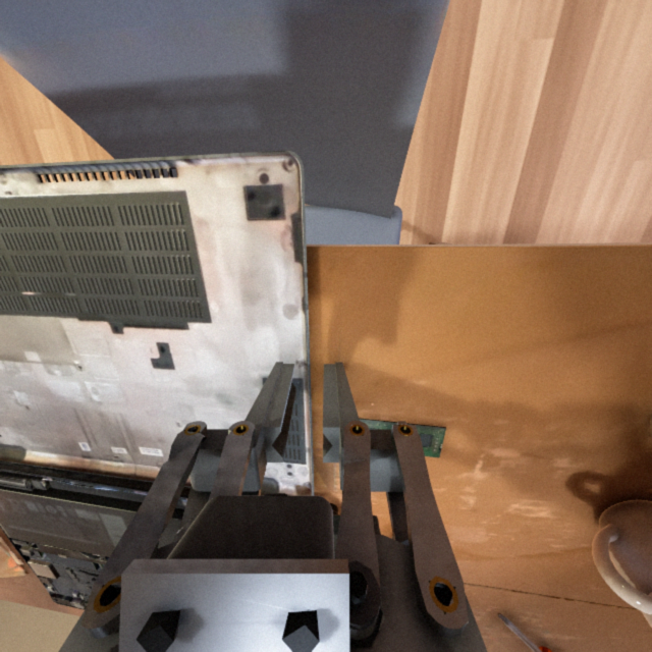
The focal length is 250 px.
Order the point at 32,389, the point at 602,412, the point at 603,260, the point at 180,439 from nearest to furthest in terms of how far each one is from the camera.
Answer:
the point at 180,439 < the point at 603,260 < the point at 602,412 < the point at 32,389

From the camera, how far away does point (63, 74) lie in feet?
0.82

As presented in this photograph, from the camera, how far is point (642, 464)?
167 millimetres

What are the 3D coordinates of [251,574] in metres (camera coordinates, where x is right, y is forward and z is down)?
(-0.009, 0.030, 0.029)

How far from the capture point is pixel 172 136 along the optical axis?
31.5cm

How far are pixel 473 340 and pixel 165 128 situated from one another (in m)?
0.41

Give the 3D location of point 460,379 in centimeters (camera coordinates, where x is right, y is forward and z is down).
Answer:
(8.7, 16.3, 3.5)

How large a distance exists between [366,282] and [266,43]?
22.9 centimetres

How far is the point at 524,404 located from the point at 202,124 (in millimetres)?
420

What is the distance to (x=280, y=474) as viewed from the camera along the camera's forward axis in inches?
8.39

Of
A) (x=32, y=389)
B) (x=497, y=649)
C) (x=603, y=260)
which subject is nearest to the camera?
(x=603, y=260)

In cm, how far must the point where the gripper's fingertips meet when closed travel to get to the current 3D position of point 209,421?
10.1

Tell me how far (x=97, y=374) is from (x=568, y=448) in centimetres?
35.2

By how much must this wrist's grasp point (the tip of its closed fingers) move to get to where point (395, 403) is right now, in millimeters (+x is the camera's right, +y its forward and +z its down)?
(60, 13, 20)

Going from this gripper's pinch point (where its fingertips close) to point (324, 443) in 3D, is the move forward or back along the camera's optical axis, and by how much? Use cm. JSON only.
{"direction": "back", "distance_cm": 4.1}

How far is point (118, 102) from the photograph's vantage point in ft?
0.91

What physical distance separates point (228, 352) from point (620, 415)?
25.5 centimetres

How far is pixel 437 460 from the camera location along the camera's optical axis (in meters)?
0.19

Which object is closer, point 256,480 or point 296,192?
point 256,480

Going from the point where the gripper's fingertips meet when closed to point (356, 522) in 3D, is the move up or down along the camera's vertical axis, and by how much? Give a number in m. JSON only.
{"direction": "down", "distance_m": 0.019}

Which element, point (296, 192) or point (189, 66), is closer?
point (296, 192)

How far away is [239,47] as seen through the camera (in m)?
0.21

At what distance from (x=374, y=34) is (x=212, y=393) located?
0.972ft

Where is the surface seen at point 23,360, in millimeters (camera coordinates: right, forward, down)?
(-249, 208, 28)

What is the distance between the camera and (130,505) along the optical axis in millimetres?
235

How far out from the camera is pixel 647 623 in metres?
0.22
